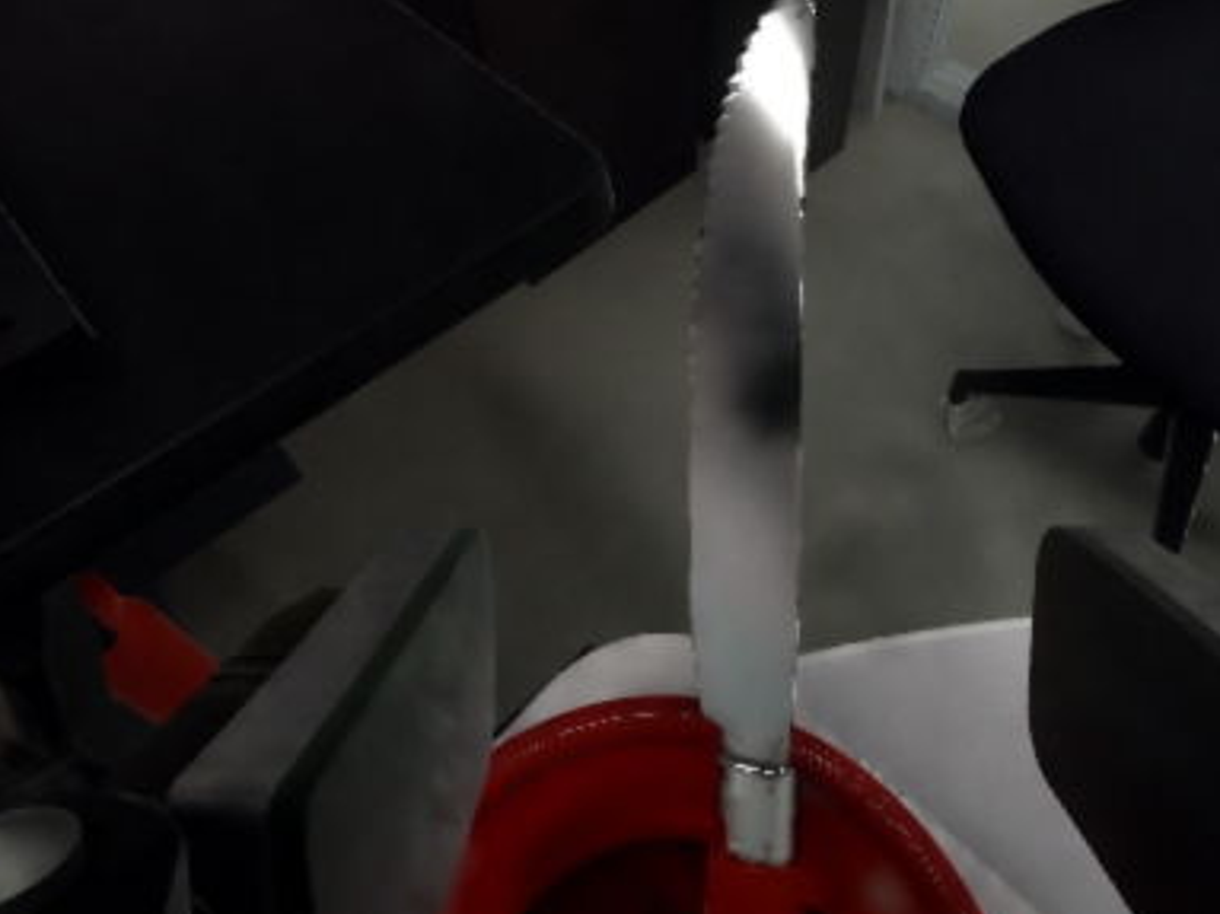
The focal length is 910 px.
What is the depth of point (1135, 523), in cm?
103.8
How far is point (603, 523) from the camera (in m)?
1.042
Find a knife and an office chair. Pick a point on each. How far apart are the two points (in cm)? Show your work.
Knife: pixel (750, 189), depth ~ 12.7 cm
Office chair: pixel (1202, 186), depth ~ 72.3 cm
Gap in the image plane ~ 41.6 cm
Depth gap = 72.3 - 12.7 = 59.6 cm
Distance = sqrt(gap in the image plane**2 + depth gap**2) = sqrt(41.6**2 + 59.6**2) = 72.7 cm
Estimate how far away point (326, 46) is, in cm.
30.0
